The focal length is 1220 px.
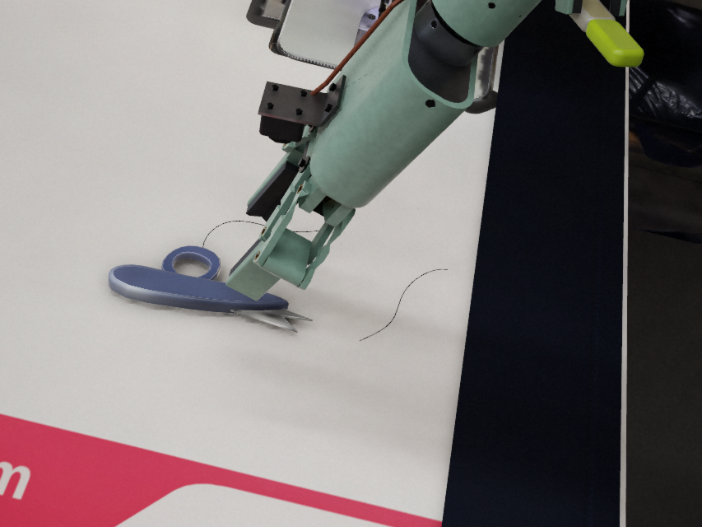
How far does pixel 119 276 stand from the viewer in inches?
30.85

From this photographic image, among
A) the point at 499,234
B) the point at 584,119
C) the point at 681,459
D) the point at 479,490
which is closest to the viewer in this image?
the point at 479,490

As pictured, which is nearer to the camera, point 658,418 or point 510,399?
point 510,399

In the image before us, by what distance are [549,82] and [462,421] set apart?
0.367 m

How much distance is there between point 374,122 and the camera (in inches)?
24.32

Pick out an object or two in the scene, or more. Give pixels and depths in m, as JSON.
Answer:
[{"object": "blue thread snips", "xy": [125, 282], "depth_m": 0.781}, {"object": "small rounded green block", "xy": [610, 31], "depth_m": 0.933}]

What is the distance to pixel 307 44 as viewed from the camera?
99.6cm

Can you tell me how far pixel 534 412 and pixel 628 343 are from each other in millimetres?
679

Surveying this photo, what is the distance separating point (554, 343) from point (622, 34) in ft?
0.860

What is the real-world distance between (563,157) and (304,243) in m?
0.331

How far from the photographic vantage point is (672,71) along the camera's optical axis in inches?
70.65

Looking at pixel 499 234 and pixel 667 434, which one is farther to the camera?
pixel 667 434

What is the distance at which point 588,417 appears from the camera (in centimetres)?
79.1

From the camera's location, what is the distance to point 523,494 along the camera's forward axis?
0.741 m

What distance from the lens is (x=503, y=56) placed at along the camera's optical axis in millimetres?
1033

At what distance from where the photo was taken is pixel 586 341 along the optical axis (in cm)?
83.4

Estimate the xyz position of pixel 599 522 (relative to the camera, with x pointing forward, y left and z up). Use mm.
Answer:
(738, -150, -156)

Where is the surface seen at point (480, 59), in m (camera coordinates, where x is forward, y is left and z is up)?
(1.026, -0.108, 0.171)
